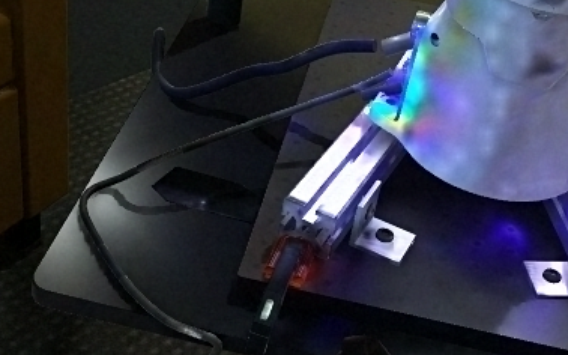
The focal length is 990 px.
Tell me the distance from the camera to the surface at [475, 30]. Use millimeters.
645 millimetres.
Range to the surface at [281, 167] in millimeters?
775 millimetres.
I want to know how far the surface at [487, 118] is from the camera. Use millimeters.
665 millimetres.
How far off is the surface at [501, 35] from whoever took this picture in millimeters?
634 millimetres.
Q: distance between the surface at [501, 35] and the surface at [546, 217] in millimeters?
194 millimetres.
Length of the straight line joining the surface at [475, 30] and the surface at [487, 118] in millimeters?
61 millimetres.
